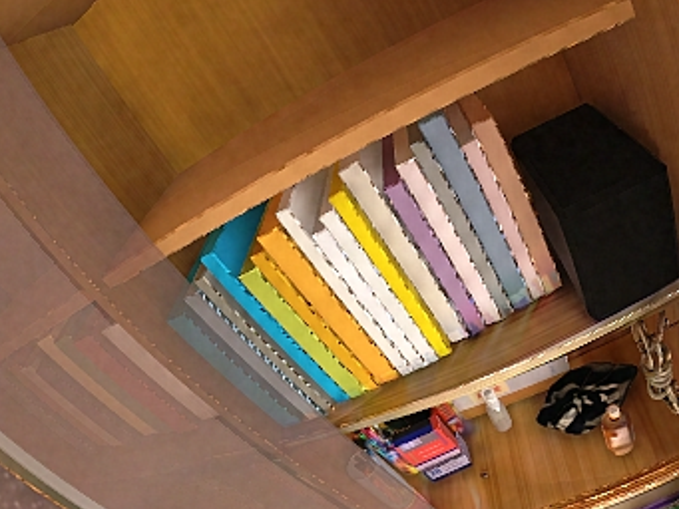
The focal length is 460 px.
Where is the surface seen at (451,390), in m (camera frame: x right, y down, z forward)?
(0.107, 0.134, 0.431)

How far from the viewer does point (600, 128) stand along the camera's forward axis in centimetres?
36.9

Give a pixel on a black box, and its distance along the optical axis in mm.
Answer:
[606, 215], 318 mm

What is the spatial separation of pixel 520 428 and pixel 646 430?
20.3cm

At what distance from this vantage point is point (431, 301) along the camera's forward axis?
442mm

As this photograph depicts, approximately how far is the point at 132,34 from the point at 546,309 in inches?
21.17

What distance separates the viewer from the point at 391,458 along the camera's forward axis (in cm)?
68.2

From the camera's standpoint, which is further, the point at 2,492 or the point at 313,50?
the point at 2,492

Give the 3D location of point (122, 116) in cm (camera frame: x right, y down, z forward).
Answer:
(-25.4, -15.6, 48.1)

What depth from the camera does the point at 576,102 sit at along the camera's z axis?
18.06 inches

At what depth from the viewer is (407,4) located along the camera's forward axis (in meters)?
0.417

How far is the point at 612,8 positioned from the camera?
8.80 inches

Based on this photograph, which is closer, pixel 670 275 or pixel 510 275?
pixel 670 275

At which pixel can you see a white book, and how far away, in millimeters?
[407, 350], 460 millimeters

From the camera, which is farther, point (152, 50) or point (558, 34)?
point (152, 50)

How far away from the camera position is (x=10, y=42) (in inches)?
13.43

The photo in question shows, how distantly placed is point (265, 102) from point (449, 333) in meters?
0.318

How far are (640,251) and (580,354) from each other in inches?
16.77

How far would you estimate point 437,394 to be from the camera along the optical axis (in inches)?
17.17
